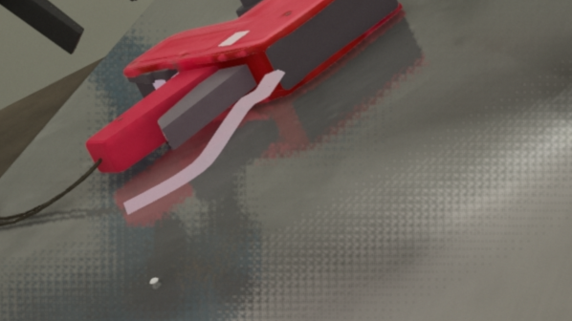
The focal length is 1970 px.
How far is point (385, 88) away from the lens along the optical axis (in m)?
1.243

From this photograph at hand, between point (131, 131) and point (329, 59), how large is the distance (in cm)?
14.2

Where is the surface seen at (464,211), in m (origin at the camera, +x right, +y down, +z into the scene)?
(0.093, 0.027, 1.026)

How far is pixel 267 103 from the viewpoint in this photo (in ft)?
4.322

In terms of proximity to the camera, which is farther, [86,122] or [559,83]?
[86,122]

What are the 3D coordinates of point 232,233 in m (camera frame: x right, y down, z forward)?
(-0.031, 0.042, 1.140)

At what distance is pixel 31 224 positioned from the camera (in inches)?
51.61

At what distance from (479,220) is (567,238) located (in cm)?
7.2

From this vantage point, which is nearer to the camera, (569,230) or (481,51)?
(569,230)

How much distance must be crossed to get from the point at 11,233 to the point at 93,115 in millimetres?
181

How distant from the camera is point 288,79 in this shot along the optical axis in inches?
51.46

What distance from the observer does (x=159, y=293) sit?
3.640ft

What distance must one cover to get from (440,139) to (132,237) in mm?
207

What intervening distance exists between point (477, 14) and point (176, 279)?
30.2 cm

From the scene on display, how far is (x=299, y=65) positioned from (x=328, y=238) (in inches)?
10.29

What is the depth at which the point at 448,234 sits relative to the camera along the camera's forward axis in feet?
3.315

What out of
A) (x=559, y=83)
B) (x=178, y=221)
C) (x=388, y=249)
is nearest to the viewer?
(x=388, y=249)

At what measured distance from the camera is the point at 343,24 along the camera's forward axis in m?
1.333

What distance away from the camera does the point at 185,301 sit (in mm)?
1084

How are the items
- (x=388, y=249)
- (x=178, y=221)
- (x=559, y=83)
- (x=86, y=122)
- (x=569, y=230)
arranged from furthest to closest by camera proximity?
(x=86, y=122) → (x=178, y=221) → (x=559, y=83) → (x=388, y=249) → (x=569, y=230)

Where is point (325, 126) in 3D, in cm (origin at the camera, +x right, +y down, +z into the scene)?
(2.5, -2.1, 122.9)

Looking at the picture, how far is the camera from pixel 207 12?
1580 mm

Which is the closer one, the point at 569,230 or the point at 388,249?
the point at 569,230
